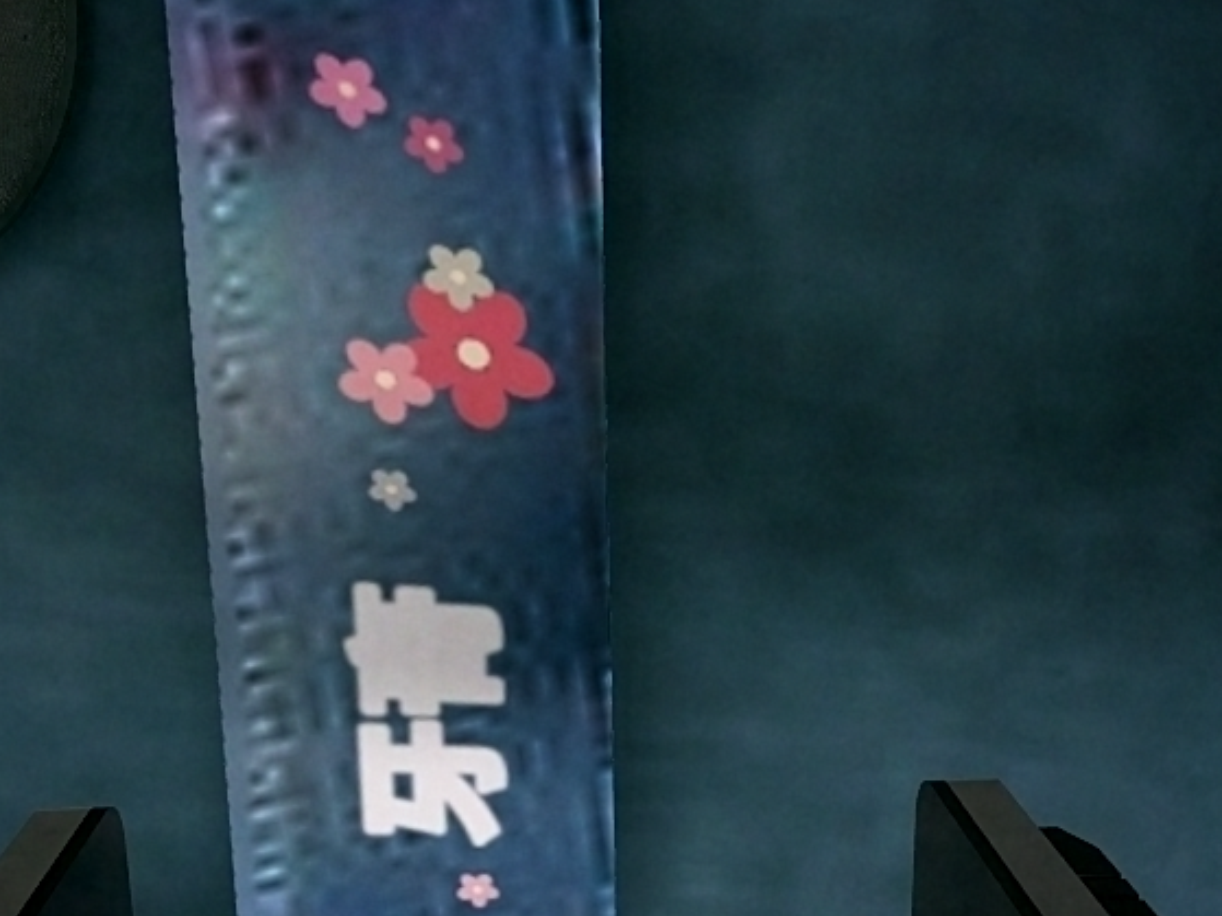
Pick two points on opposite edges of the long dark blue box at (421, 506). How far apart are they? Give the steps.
True size ≈ 4.9 cm
Endpoints: (205, 517), (607, 497)
Size in pixels = √((607 - 205)² + (517 - 497)²) = 402 px
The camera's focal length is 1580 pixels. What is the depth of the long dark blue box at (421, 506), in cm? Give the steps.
Distance = focal length × true size / size in pixels = 1580 × 4.9 / 402 = 19.3 cm
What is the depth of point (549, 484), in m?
0.193
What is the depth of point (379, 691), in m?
0.200
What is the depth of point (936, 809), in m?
0.144
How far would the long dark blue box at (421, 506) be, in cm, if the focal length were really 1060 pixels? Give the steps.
Distance = focal length × true size / size in pixels = 1060 × 4.9 / 402 = 12.9 cm
